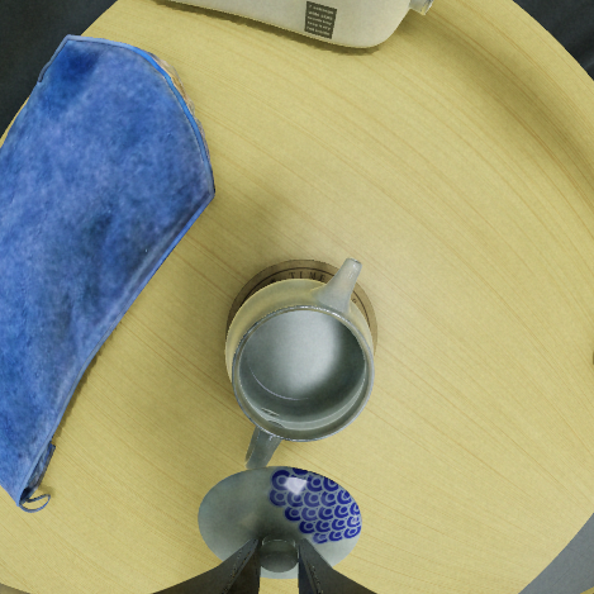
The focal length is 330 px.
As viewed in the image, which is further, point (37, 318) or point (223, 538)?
point (37, 318)

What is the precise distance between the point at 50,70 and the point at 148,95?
0.256 feet

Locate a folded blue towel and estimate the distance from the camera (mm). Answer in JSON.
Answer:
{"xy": [46, 297], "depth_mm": 182}

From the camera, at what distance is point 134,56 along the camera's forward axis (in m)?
0.17

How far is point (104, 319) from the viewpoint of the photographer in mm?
196

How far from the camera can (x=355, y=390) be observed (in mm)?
186

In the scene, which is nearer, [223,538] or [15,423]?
[223,538]

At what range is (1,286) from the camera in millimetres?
170

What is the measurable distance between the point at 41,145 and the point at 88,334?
0.14 m

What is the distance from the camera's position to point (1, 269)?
0.17 metres

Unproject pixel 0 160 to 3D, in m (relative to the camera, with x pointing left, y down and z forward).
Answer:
(0.216, -0.103, 0.153)

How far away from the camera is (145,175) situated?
0.19 m

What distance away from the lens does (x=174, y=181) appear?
0.20m

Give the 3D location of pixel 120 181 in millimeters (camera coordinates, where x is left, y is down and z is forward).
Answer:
(118, -79, 189)

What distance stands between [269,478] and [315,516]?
0.073 ft

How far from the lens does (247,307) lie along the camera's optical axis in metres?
0.17

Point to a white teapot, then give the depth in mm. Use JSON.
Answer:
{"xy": [304, 364], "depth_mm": 199}

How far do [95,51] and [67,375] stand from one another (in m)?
0.23
